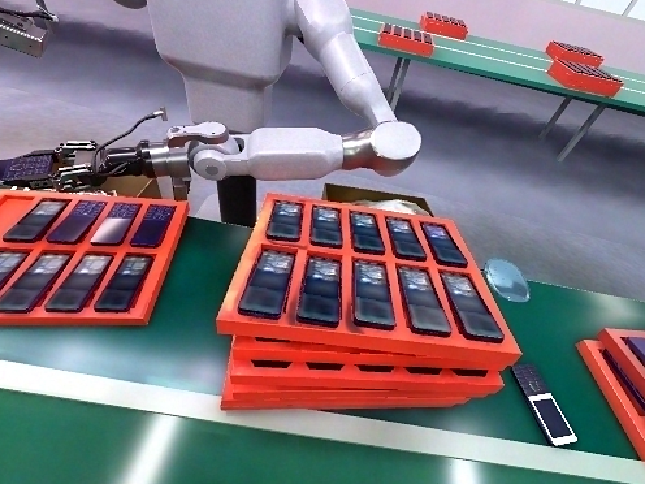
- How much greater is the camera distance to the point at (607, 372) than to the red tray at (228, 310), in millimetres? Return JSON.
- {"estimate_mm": 216}
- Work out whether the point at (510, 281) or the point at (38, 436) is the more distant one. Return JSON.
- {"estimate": "point at (510, 281)"}
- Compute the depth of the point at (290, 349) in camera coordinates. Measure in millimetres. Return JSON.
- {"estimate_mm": 405}
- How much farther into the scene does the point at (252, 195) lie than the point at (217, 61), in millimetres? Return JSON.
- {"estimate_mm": 385}
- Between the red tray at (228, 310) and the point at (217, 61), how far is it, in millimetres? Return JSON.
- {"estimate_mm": 565}
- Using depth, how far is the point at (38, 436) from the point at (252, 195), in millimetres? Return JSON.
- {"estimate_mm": 737}
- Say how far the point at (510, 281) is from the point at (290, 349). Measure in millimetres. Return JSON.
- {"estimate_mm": 606}
